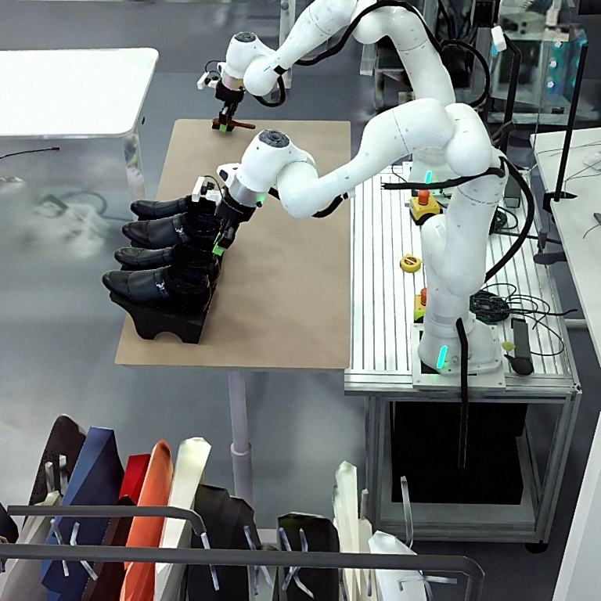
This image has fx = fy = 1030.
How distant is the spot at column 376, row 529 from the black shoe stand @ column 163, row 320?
~3.2 ft
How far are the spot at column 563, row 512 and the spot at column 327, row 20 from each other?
~5.7 ft
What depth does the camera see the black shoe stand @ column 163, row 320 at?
~8.6 ft
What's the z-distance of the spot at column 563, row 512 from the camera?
~10.9 ft
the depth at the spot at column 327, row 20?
~9.9 ft
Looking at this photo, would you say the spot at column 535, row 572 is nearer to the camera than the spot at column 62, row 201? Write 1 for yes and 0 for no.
1
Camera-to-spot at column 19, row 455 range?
~11.6 ft
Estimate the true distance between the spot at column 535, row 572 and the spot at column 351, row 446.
~2.5 ft
